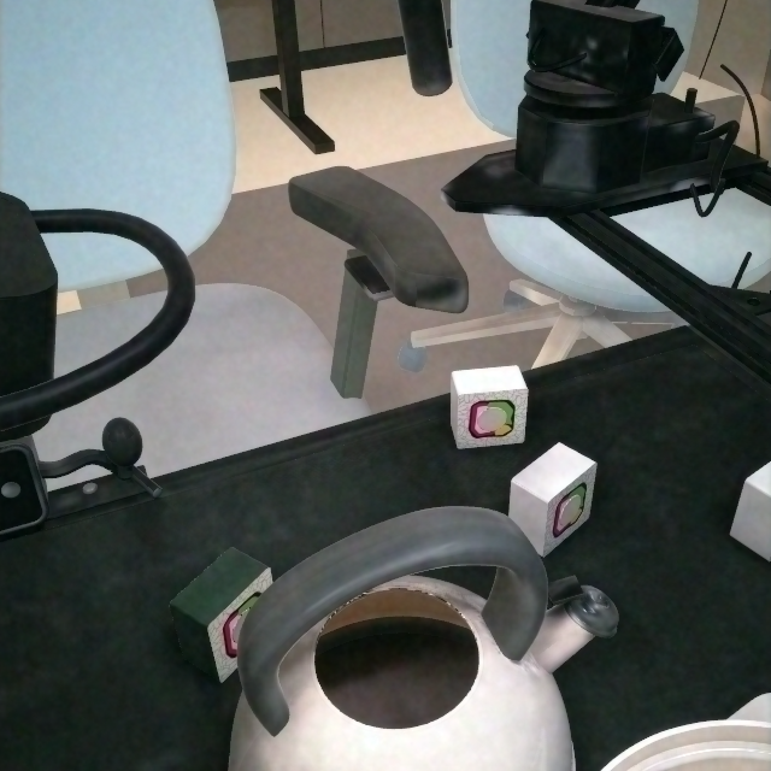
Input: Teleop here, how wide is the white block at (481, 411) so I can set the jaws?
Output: ~41 millimeters
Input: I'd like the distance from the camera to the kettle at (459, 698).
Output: ~341 millimeters
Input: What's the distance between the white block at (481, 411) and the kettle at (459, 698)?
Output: ~157 millimeters
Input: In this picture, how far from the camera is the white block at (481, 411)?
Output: ~452 millimeters
